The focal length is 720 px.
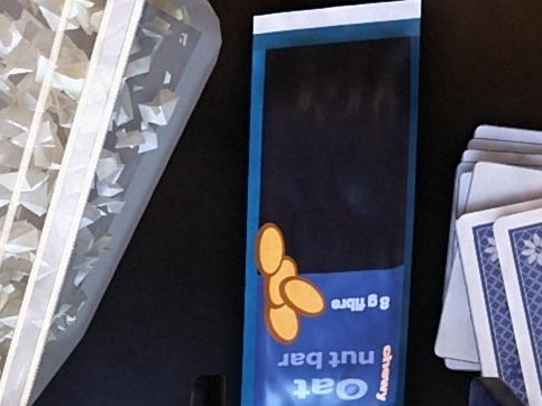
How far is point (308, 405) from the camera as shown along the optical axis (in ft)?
0.74

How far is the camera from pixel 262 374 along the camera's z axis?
222 millimetres

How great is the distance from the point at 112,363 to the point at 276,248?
0.07 meters

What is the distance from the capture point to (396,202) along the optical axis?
0.695 ft

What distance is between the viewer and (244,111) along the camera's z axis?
224mm

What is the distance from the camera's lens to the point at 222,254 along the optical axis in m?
0.23

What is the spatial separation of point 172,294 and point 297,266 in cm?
4.6

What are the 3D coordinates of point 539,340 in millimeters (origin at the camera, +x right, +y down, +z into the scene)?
(82, 42, 225)

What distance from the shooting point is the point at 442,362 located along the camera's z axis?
23.8 centimetres

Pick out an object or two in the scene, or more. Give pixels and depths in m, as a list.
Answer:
- snack bar wrapper (300,344): 0.220 m
- playing card (489,315): 0.226 m

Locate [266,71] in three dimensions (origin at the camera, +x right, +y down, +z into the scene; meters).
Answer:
(-0.001, -0.038, 0.210)

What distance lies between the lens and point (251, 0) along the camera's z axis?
218 mm

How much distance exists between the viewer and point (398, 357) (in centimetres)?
22.4

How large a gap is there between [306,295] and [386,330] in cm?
2.6

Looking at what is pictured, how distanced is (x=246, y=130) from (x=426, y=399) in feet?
0.35

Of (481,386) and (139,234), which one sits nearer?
(481,386)
